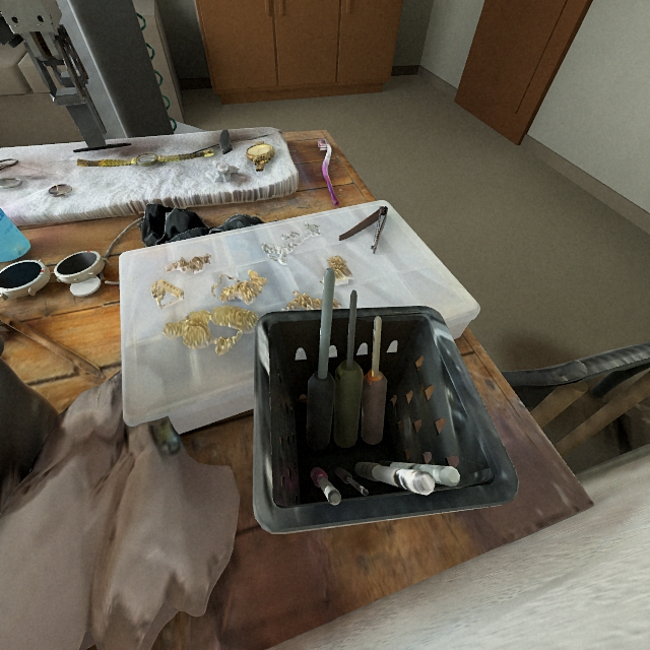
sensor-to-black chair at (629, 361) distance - 39 centimetres
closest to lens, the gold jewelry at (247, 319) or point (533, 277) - The gold jewelry at (247, 319)
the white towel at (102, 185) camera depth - 42 centimetres
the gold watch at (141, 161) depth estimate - 45 centimetres
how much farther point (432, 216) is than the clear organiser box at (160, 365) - 141 centimetres
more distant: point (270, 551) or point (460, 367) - Point (270, 551)
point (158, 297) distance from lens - 27 centimetres
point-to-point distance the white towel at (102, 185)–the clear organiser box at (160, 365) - 33 centimetres
